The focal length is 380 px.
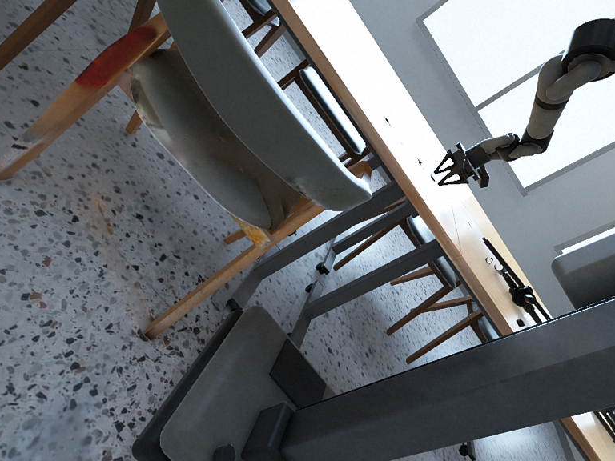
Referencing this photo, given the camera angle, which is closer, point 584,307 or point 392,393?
point 584,307

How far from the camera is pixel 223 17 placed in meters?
0.516

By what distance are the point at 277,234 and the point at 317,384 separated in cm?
51.0

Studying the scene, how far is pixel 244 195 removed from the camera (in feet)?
2.928

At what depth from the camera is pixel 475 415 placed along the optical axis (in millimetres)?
633

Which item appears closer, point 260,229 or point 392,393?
point 392,393

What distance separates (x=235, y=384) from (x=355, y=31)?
48.73 inches

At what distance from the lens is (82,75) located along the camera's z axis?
80.0cm

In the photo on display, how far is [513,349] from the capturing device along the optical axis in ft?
2.077

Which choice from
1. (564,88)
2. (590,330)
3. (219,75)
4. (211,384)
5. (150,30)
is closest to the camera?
(219,75)

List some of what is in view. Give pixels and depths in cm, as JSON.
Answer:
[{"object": "chair", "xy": [245, 156], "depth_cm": 96.8}, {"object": "black stand", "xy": [519, 292], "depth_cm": 116.6}]

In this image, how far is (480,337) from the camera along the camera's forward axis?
86.55 inches

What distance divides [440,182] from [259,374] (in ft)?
2.318

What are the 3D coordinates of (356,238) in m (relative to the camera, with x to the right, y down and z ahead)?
(0.247, 0.037, 1.924)

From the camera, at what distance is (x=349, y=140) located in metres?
1.786

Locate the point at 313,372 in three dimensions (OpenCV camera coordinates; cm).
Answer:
(1.8, 42.7, 115.6)

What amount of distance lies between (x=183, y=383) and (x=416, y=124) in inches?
47.39

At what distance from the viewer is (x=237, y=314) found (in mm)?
1166
